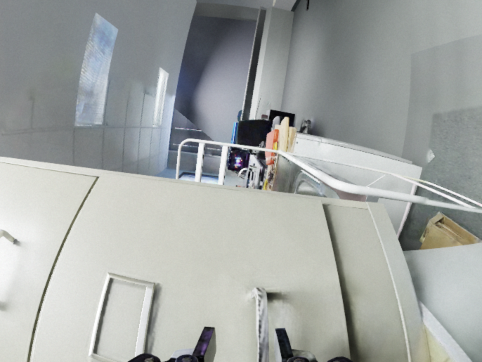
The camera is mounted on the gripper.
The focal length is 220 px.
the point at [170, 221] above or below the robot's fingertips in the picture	Above
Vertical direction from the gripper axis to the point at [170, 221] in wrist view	Up
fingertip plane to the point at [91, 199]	8 centimetres
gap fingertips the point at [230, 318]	4 centimetres
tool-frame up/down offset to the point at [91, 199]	Up 10 centimetres
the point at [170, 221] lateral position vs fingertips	Left 8 centimetres
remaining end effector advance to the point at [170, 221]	9 centimetres
